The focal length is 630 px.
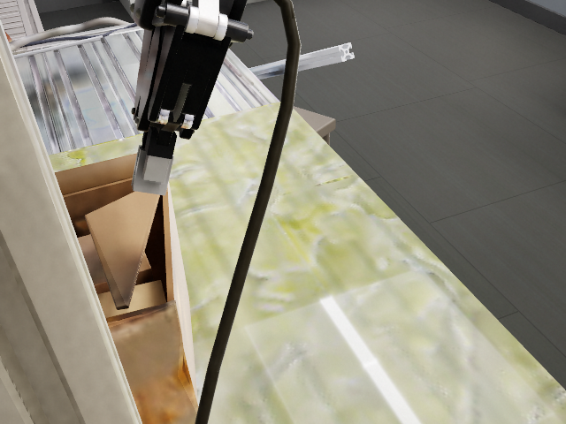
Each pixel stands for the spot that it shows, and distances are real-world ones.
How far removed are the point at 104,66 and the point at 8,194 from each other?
3.141 feet

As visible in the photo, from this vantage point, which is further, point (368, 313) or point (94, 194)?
point (368, 313)

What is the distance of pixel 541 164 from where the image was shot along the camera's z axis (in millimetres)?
2085

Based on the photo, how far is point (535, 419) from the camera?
464 millimetres

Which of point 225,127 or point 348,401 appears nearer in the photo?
point 348,401

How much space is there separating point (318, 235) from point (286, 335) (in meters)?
0.137

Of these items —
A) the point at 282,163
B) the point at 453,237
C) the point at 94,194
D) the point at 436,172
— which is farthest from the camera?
the point at 436,172

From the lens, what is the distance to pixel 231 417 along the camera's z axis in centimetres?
47.4

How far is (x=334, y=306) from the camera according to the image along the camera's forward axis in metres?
0.562

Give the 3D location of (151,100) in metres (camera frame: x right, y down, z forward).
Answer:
(-0.066, -0.056, 0.318)

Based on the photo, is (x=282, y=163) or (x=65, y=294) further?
(x=282, y=163)

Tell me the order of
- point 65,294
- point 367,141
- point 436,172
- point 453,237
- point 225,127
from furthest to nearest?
point 367,141
point 436,172
point 453,237
point 225,127
point 65,294

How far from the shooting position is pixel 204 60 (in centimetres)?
29.7

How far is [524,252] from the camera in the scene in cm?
174.1

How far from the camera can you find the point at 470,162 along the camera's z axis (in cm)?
210.8

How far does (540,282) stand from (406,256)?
1.178 m

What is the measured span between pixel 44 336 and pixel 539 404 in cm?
44.3

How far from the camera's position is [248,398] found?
48.7cm

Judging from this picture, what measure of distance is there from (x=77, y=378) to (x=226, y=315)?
6.4cm

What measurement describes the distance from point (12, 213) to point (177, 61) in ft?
0.671

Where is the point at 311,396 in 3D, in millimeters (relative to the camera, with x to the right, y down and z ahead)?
(22, 142, 487)

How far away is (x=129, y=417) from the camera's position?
141 millimetres

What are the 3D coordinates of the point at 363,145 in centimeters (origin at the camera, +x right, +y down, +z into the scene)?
(28.4, -23.4, 222.2)
